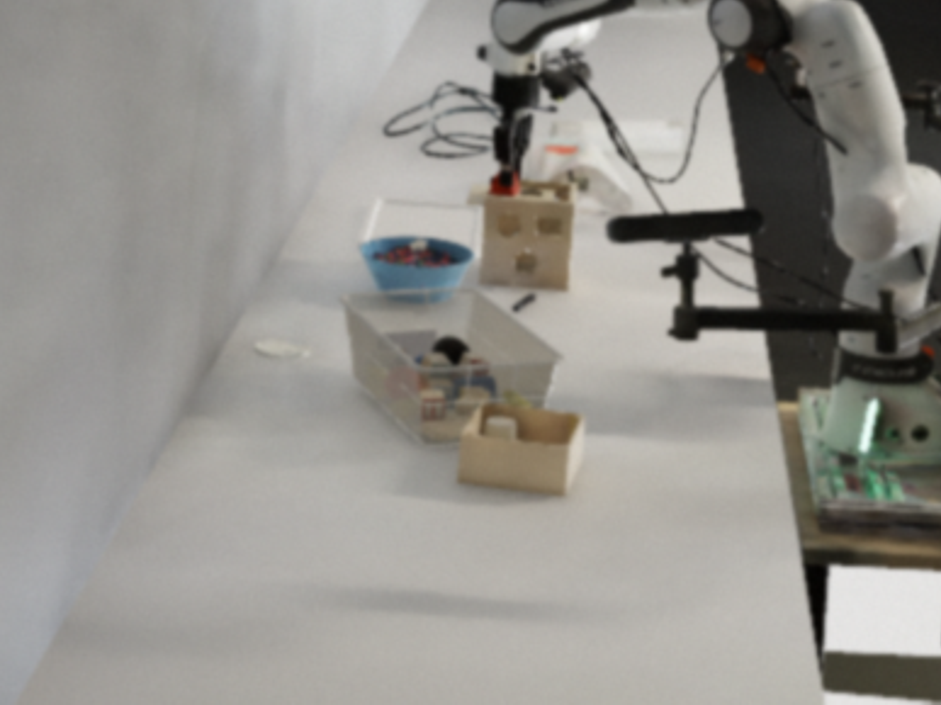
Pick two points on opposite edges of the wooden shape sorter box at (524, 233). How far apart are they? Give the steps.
Actual span: about 14.2 cm
Opposite edges: (482, 230), (573, 237)
Span in the image = sqrt((573 - 482)^2 + (237 - 230)^2) = 91 px
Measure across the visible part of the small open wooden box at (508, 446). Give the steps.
Actual span: about 15.5 cm
Opposite edges: (459, 440), (580, 456)
Span in the image = sqrt((580 - 459)^2 + (456 - 440)^2) = 122 px
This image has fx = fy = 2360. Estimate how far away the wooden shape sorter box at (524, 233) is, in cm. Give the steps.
Depth = focal length * actual span / span in the image = 2360 * 14.2 / 91 = 368.3 cm
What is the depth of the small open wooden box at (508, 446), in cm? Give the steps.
Depth = focal length * actual span / span in the image = 2360 * 15.5 / 122 = 299.8 cm
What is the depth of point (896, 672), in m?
4.90
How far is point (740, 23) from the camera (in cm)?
319.3
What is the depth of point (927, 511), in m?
3.07
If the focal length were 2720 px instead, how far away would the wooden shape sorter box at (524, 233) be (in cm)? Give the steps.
Depth = focal length * actual span / span in the image = 2720 * 14.2 / 91 = 424.4 cm
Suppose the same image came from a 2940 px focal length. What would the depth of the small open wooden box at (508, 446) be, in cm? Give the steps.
Depth = focal length * actual span / span in the image = 2940 * 15.5 / 122 = 373.5 cm
